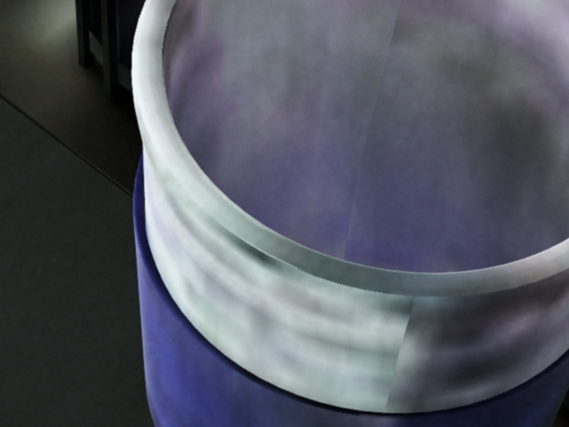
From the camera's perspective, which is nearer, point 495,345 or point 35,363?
point 495,345

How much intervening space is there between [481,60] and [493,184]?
0.030m

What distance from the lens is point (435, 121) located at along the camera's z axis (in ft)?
1.377

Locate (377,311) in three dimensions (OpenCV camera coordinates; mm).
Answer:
(14, 15, 332)

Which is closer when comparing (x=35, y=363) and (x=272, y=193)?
(x=272, y=193)

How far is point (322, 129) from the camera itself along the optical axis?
1.392 ft

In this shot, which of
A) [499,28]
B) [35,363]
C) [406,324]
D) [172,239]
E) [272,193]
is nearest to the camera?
[406,324]

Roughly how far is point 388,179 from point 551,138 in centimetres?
4.7

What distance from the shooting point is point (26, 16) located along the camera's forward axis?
1.857ft

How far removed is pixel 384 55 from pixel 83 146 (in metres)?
0.150

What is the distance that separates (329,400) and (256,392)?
13 millimetres

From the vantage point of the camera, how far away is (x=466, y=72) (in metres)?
0.407

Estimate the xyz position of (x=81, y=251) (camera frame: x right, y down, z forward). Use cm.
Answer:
(-4.9, 0.9, 52.3)

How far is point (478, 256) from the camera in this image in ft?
1.435

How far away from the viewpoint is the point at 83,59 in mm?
553

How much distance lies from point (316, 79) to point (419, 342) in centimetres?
8.6

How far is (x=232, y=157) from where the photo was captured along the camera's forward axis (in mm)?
416

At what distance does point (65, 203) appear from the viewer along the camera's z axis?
531mm

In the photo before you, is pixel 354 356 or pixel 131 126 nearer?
pixel 354 356

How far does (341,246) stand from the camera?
1.487 feet

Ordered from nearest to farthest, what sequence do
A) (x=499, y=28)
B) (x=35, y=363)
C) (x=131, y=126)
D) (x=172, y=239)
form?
(x=172, y=239), (x=499, y=28), (x=35, y=363), (x=131, y=126)

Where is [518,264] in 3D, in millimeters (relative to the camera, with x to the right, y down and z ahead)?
(36, 8, 332)

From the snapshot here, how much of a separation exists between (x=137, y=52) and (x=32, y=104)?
0.661 feet
